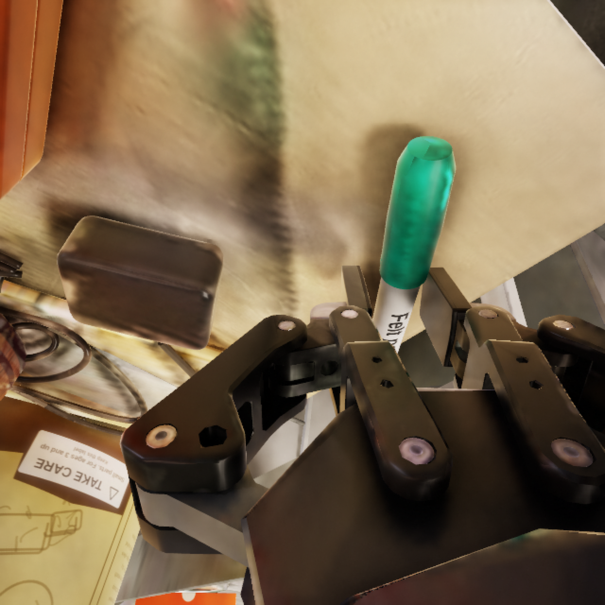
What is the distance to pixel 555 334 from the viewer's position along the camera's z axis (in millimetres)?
115

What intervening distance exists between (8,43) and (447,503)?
13.3 cm

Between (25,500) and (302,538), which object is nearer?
(302,538)

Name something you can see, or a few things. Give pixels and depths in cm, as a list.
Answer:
- dark charger (174,285): 15.7 cm
- dark brown cable (30,321): 20.9 cm

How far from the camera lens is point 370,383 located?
0.291 feet

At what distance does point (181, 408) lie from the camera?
89mm

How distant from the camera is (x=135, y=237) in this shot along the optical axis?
0.546ft

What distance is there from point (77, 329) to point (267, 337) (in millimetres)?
144

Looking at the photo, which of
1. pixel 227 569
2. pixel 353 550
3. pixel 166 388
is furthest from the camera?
pixel 227 569

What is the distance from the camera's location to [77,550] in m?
0.269

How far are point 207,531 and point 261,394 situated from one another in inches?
1.78

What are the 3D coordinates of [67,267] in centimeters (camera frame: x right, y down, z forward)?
(-8.4, -1.3, 15.7)

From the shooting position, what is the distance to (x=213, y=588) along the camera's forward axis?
731mm

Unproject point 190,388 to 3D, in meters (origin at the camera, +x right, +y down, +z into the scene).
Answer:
(-0.024, 0.019, 0.096)

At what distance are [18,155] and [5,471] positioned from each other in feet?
0.705

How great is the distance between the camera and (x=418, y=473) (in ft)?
0.223

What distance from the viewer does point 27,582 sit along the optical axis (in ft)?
0.799

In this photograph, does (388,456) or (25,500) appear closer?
(388,456)
